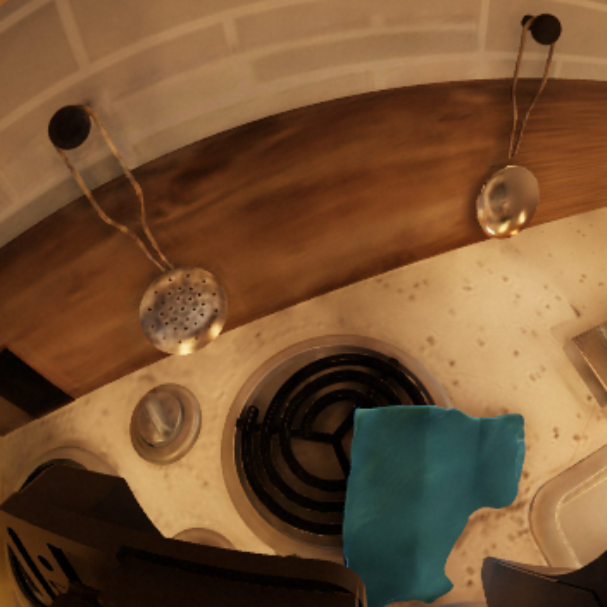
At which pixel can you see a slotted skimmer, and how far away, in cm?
(173,337), 22.2 cm

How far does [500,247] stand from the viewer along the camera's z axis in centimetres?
26.5

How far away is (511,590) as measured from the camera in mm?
83

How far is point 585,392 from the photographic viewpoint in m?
0.18

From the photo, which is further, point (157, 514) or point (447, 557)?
point (157, 514)

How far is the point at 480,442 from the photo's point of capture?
17.1 cm

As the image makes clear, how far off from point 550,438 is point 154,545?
0.696ft

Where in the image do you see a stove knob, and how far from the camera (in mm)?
(161,406), 229 mm

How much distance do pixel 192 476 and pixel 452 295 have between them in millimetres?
202

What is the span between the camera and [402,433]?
0.17 m

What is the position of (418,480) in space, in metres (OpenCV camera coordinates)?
(0.049, 0.078, 0.153)

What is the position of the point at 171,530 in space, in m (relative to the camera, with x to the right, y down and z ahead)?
(-0.084, 0.125, 0.192)

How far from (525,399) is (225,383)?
0.605ft

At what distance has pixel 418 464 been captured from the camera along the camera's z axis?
157 millimetres

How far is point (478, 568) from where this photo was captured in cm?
14.6

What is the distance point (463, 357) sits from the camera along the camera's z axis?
0.715 feet

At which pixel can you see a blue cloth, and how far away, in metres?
(437, 471), 0.156 metres

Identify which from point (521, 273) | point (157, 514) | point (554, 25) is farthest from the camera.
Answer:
point (521, 273)

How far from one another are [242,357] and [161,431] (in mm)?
71

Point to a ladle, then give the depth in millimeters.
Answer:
[502,219], 234 millimeters

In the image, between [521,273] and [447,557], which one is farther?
[521,273]
